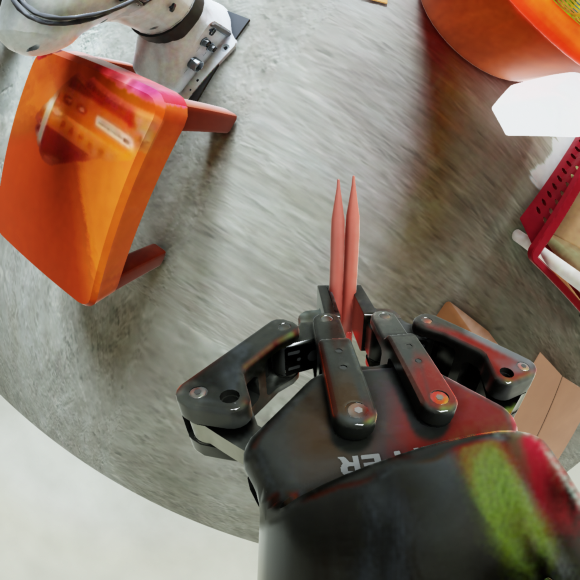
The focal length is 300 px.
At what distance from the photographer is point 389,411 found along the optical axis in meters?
0.080

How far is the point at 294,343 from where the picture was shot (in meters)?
0.120

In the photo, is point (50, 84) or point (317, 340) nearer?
point (317, 340)

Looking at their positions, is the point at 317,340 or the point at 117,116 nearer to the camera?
the point at 317,340

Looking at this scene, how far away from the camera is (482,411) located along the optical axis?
0.074 metres

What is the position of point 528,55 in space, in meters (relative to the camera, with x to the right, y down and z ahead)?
(0.330, -0.324, 0.232)

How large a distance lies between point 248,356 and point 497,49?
52.5 centimetres

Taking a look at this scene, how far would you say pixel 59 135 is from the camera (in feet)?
0.905

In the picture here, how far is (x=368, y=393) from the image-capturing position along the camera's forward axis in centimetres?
7.9

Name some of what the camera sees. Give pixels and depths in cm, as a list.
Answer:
- orange stool [68, 222]: 32.8 cm

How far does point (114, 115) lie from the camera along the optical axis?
26.5cm

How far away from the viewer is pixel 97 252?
0.343 m

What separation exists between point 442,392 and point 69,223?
44.4 centimetres

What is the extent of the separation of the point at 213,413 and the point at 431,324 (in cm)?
9.4

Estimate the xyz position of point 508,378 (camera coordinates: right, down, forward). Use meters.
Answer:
(0.075, 0.030, 0.082)

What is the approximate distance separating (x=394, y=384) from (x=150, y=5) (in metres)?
0.445

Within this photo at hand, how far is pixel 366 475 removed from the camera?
1.58 inches

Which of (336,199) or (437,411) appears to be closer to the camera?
(437,411)
